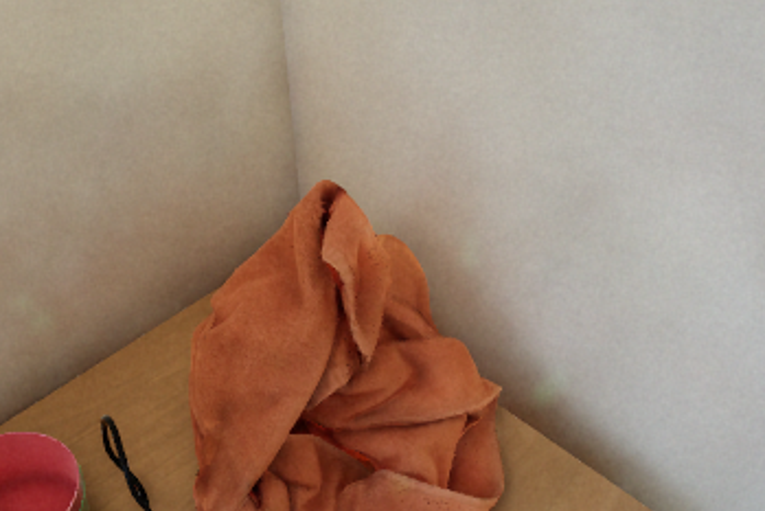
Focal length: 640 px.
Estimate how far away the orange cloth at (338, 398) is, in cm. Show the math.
Real size ≈ 23.5 cm
Edge pixels: (192, 495), (438, 333)
Apparent size = sqrt((438 - 192)^2 + (495 - 333)^2) = 295 px
Distance = focal length * real size / apparent size = 640 * 23.5 / 295 = 51.0 cm
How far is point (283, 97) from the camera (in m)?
0.676
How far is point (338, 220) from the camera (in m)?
0.483
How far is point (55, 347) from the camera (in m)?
0.617
